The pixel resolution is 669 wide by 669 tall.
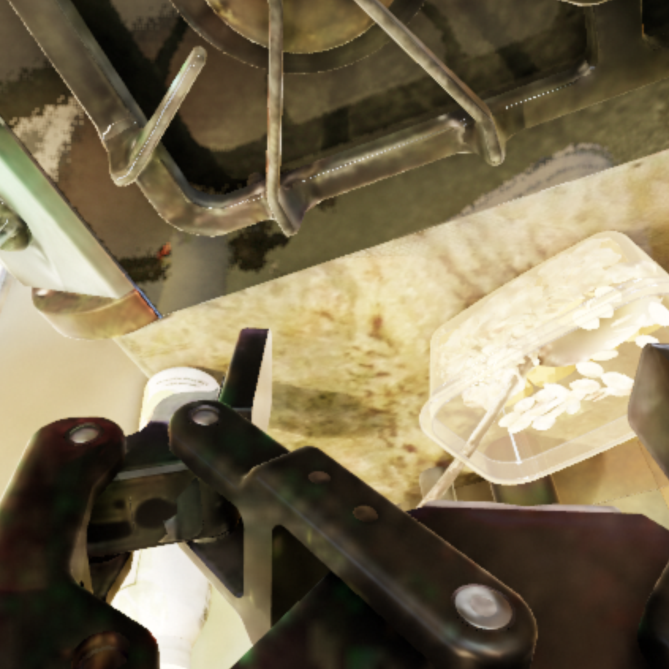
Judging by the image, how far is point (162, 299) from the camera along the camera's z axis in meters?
0.422

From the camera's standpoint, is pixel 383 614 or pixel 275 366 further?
pixel 275 366

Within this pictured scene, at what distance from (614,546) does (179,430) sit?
0.067m

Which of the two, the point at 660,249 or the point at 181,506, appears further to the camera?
the point at 660,249

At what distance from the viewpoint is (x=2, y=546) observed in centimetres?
8.5

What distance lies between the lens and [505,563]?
0.294 feet

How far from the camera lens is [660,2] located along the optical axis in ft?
1.017

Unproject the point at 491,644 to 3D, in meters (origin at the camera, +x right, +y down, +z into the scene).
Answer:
(0.016, 0.031, 0.070)

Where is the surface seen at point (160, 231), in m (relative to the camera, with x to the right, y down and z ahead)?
(-0.098, -0.058, 0.385)

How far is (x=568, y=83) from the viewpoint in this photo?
307mm

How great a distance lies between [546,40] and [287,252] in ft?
0.580

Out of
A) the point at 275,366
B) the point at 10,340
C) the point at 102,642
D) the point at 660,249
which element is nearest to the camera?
the point at 102,642

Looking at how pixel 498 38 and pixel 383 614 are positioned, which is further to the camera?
pixel 498 38

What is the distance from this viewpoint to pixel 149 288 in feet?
1.362

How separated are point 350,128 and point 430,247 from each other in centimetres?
9.6

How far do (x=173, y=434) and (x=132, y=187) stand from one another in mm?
280

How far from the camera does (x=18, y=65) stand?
31.2 cm

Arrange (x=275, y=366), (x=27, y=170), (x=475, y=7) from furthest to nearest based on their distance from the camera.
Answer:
(x=275, y=366), (x=27, y=170), (x=475, y=7)

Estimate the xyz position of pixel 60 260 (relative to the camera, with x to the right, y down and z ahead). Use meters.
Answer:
(-0.161, -0.044, 0.404)

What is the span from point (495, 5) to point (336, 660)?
304 millimetres

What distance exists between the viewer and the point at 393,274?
0.422 m

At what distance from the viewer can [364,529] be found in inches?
3.30

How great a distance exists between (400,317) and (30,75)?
0.252 meters
